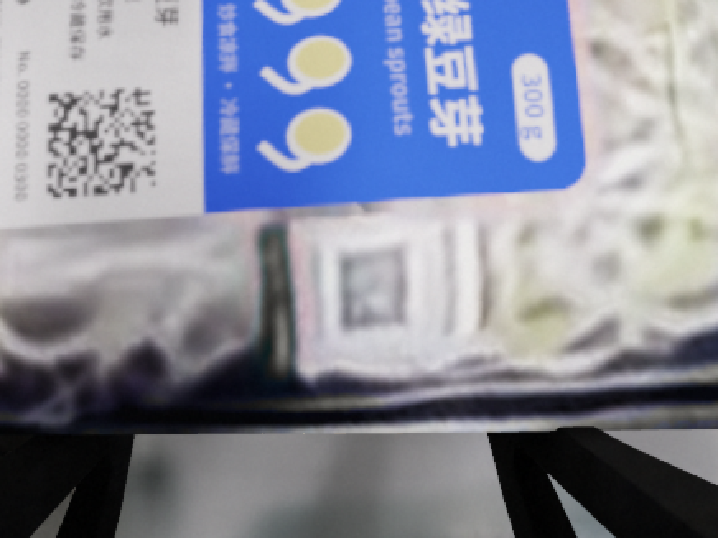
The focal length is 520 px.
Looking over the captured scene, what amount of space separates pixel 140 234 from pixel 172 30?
0.114ft

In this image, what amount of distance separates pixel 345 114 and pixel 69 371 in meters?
0.06

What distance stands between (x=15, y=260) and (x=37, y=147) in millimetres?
19

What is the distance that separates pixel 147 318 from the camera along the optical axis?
8.0 centimetres

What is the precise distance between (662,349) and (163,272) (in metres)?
0.08

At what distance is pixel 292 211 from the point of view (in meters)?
0.08

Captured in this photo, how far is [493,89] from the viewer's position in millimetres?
89

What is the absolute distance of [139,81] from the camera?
8.3 centimetres

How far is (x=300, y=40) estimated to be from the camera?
0.09 meters

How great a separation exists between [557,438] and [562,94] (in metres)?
0.06

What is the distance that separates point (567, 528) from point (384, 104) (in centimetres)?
8.3

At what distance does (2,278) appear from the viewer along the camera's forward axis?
0.08 metres

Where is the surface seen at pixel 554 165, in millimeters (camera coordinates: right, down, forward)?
(30, -16, 88)

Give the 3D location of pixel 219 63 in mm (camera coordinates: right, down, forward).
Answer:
(-23, -33, 85)

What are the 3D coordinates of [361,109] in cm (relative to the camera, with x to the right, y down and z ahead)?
(0.0, -2.5, 8.5)

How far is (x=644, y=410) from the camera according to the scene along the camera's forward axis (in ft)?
0.30

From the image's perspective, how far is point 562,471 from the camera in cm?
8.8

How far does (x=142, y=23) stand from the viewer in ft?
0.28
